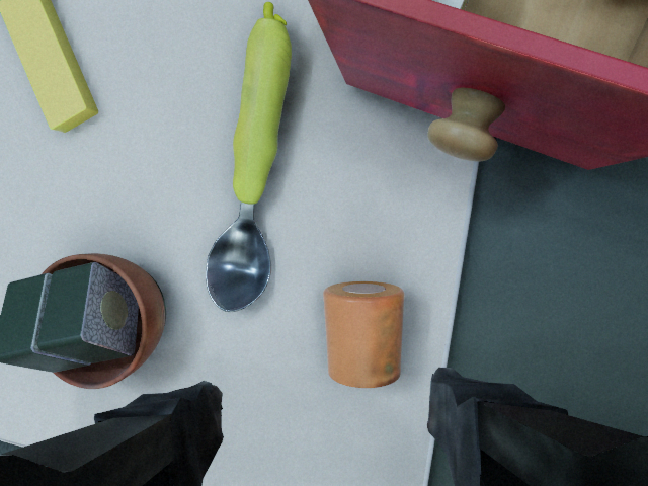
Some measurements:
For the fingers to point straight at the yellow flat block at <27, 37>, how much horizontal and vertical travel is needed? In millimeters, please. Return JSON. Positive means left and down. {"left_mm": 157, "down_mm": -147}
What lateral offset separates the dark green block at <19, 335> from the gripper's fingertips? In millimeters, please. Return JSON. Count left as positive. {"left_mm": 131}
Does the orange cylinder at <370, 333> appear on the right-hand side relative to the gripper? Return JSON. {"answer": true}
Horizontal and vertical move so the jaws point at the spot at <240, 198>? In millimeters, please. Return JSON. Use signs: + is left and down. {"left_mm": 41, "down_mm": -60}
